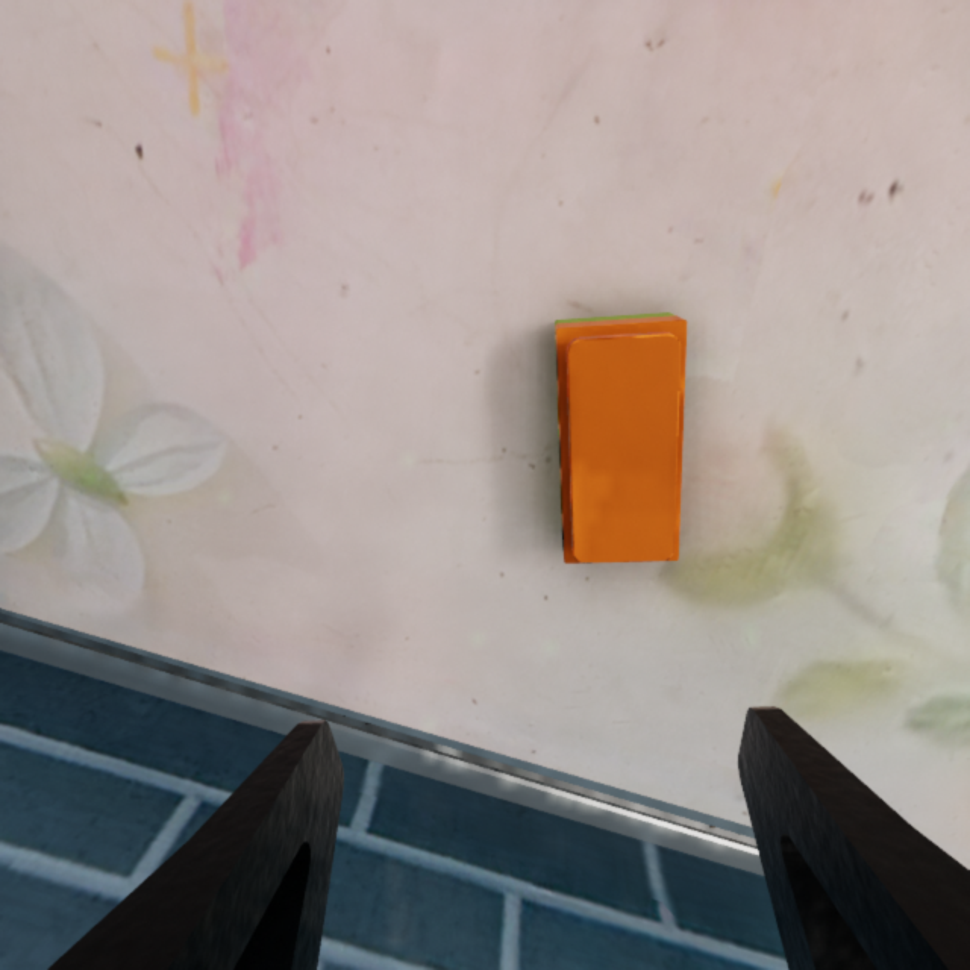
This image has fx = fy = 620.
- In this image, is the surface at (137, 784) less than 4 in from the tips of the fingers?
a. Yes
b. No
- b
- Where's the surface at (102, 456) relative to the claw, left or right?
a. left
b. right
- a
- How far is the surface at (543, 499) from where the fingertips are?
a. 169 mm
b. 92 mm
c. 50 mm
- b
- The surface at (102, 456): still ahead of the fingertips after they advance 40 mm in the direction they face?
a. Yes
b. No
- a
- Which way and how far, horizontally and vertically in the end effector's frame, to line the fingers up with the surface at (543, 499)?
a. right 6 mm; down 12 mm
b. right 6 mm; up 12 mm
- a
